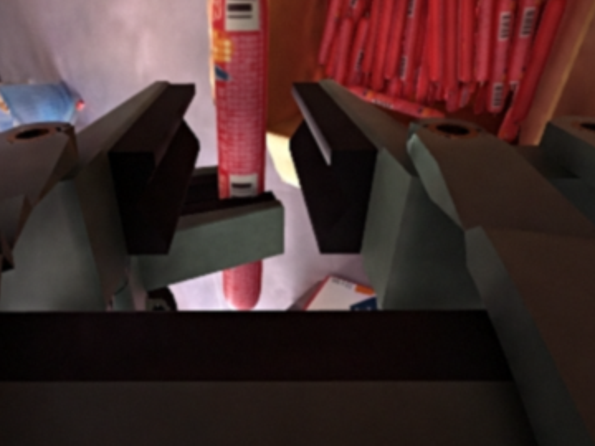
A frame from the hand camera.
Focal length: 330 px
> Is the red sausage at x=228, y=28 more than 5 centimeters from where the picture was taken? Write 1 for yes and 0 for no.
1
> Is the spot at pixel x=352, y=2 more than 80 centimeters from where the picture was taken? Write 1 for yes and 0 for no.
0
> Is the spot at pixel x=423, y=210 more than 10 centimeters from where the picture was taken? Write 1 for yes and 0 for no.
0
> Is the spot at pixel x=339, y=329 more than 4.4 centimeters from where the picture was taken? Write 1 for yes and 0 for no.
0
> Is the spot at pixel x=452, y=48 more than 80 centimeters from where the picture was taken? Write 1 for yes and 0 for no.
0
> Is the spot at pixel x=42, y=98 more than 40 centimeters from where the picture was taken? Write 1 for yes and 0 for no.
1
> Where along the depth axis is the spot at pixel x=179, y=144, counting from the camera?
8.3 centimeters
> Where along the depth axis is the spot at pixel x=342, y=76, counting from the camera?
49.1 centimeters
